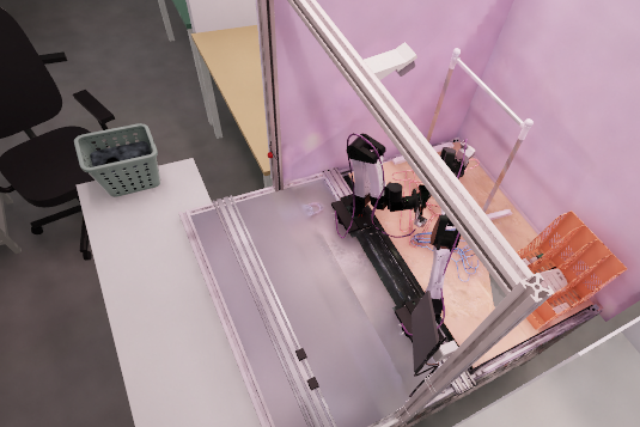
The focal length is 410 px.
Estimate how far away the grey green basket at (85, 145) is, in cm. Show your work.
True size: about 27.6 cm
Edges: (112, 129), (125, 194)
Apparent size = sqrt((125 - 112)^2 + (194 - 129)^2) = 66 px
Distance = focal length * true size / apparent size = 410 * 27.6 / 66 = 171.5 cm
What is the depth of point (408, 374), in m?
1.544
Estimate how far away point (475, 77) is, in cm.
164.7
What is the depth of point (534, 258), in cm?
188.9
